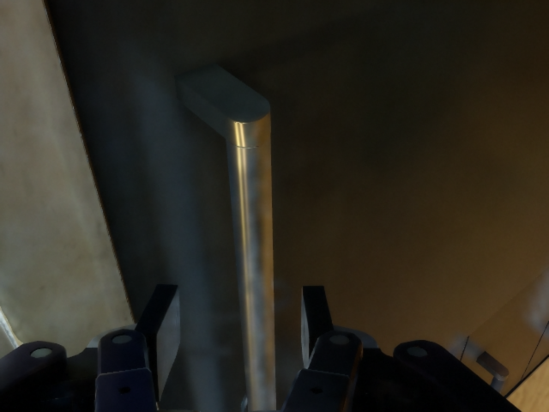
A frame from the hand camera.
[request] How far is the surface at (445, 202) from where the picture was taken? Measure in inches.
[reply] About 14.0 inches
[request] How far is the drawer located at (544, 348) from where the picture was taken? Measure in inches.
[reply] About 33.7 inches
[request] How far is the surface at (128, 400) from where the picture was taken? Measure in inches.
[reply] About 4.6 inches
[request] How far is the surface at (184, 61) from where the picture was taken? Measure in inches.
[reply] About 7.0 inches
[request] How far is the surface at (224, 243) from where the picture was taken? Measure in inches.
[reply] About 9.3 inches
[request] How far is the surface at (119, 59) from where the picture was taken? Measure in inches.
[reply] About 6.4 inches
